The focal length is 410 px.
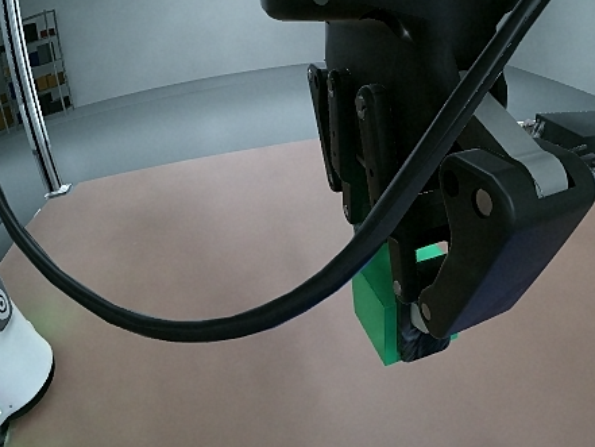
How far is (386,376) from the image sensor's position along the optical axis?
15.67 inches

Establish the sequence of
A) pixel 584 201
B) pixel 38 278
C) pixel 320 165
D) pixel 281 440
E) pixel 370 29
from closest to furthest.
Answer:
pixel 584 201 → pixel 370 29 → pixel 281 440 → pixel 38 278 → pixel 320 165

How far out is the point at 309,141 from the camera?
1027mm

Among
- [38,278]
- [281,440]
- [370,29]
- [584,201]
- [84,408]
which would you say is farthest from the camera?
[38,278]

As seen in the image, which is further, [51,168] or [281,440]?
[51,168]

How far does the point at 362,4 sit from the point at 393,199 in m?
0.041

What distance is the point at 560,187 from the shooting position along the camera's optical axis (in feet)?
0.211

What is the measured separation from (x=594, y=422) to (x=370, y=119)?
40.3cm

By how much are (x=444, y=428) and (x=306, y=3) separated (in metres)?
0.375

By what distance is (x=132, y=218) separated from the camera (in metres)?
0.770

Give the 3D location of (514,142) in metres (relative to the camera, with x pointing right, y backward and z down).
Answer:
(0.042, -0.070, -0.016)

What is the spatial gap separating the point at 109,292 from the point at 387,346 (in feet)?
1.755

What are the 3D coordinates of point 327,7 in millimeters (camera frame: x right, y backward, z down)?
(5, -78, -46)

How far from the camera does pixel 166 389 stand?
1.349ft

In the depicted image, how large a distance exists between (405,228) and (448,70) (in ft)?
0.159

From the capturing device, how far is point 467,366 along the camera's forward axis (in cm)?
39.0

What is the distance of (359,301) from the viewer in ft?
0.556

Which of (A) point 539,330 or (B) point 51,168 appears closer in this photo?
(A) point 539,330

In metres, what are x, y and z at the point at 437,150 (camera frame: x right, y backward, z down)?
(0.026, -0.071, -0.014)

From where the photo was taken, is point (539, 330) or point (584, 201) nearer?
point (584, 201)

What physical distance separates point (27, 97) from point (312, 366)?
2.951 feet

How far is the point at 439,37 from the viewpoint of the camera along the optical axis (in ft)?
0.243

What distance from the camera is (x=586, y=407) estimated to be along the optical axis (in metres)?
0.309
